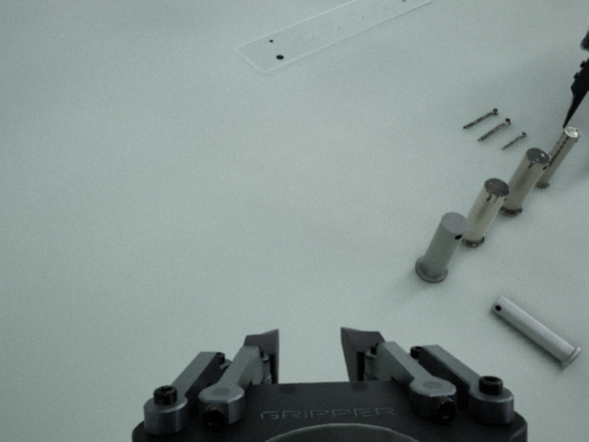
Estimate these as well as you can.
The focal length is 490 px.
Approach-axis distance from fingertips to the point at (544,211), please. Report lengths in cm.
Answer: That'd be 21.3cm.
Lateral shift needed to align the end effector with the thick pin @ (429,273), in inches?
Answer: Roughly 4.0in to the right.
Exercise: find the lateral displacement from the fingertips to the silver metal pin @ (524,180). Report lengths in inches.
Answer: Probably 7.3in to the right.
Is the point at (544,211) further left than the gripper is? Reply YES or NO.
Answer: NO
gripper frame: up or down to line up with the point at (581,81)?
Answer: Move up.
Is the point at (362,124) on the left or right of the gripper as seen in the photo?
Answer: It's right for the point at (362,124).
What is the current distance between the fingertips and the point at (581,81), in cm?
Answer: The gap is 34.1cm.
